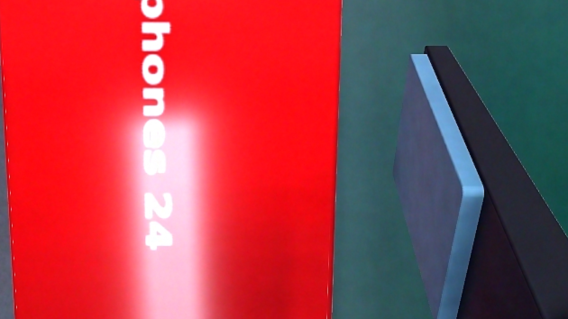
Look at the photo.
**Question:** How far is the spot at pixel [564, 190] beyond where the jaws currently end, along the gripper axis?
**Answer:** Measured along the approach axis, the fingertips are short of the spot at pixel [564, 190] by 14.5 cm.

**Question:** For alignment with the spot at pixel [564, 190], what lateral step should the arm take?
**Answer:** To be in line with the spot at pixel [564, 190], the fingertips should slide 15.9 cm to the right.

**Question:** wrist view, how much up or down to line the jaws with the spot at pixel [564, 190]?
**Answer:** The up/down move of the end effector in its own frame that lines it up with the spot at pixel [564, 190] is 14.4 cm down.

